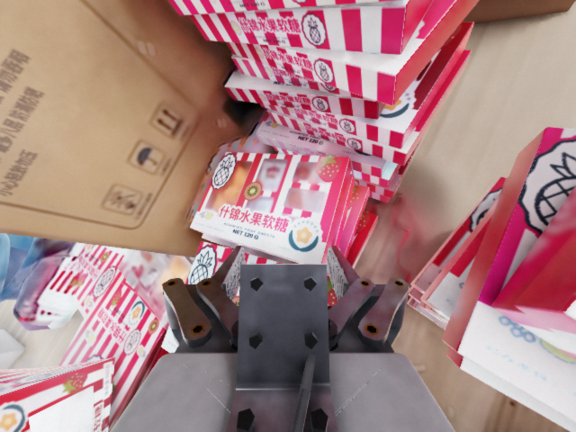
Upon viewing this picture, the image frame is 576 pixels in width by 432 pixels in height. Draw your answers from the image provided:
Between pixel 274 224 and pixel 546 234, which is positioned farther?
pixel 274 224

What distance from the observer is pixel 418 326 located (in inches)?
10.58

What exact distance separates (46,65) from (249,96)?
0.593 feet

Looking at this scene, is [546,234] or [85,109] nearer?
[546,234]

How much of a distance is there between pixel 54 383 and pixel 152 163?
1.167 ft

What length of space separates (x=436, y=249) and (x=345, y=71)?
0.275 metres

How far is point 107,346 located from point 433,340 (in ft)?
1.879

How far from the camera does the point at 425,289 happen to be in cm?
18.0

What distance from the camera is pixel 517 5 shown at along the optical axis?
335 millimetres

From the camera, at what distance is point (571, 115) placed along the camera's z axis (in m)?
0.278

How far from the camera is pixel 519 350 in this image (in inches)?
3.28

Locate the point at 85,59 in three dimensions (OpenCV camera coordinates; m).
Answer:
(-0.174, -0.134, 0.170)

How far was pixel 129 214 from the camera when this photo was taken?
24.3 cm

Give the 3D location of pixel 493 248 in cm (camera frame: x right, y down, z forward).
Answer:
(10.5, 1.7, 10.1)

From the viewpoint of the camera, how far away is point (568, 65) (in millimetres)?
298

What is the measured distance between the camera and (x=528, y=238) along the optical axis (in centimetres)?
9.4

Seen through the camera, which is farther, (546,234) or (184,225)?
(184,225)
